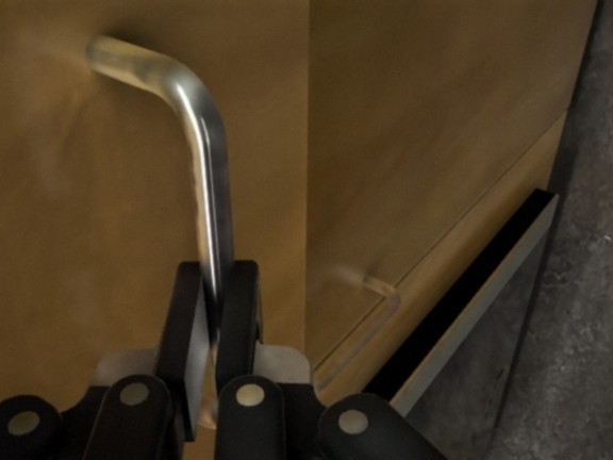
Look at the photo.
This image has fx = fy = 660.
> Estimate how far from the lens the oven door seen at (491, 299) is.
Approx. 0.671 metres.
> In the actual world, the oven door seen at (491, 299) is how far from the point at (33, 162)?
Approx. 0.595 metres.
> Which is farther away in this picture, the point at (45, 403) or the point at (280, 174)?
The point at (280, 174).
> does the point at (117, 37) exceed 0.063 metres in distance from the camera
Yes.
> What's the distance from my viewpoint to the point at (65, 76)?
Approx. 0.134 metres.
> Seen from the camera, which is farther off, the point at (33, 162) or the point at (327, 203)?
The point at (327, 203).
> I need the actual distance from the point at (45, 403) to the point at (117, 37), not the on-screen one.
Approx. 0.076 metres.
